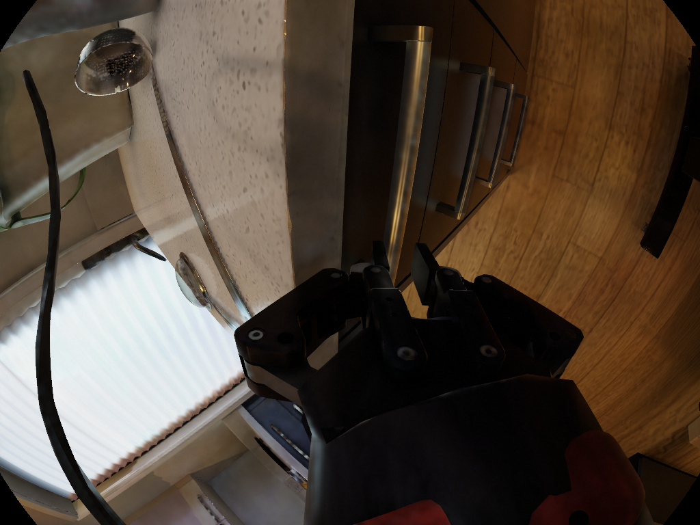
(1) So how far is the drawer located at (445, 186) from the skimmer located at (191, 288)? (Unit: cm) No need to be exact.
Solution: Approx. 31 centimeters
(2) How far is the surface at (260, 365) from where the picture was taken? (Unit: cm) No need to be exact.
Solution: Approx. 8 centimeters
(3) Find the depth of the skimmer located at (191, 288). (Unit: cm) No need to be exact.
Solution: Approx. 27 centimeters
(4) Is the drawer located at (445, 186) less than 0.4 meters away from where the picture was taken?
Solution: Yes
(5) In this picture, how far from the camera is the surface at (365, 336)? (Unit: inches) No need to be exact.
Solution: Approx. 4 inches
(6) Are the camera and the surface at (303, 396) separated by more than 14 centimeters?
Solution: No
